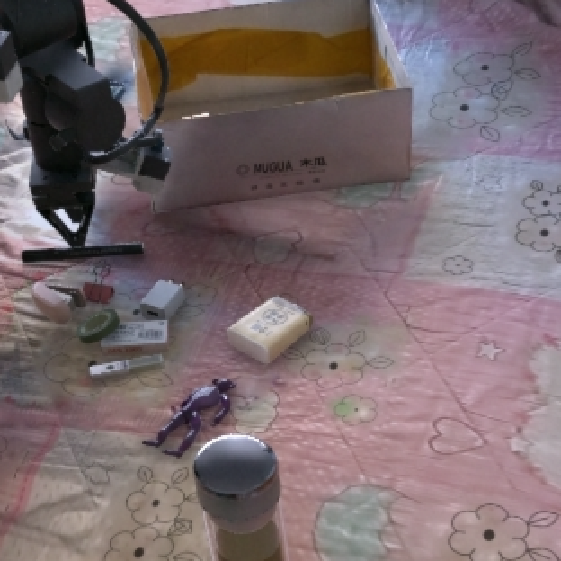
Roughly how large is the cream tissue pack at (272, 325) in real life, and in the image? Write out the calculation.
Physical span ≈ 7.8 cm
Edges: (241, 352), (296, 305)
Span in pixels = √((296 − 241)² + (352 − 305)²) = 72 px
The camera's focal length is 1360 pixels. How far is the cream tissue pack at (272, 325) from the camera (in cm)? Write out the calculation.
Distance = focal length × physical span / span in pixels = 1360 × 7.8 / 72 = 147.3 cm
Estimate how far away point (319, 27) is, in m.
1.697
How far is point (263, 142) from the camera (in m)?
1.536
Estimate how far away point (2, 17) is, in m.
1.291
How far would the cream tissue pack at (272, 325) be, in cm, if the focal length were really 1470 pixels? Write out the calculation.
Distance = focal length × physical span / span in pixels = 1470 × 7.8 / 72 = 159.2 cm
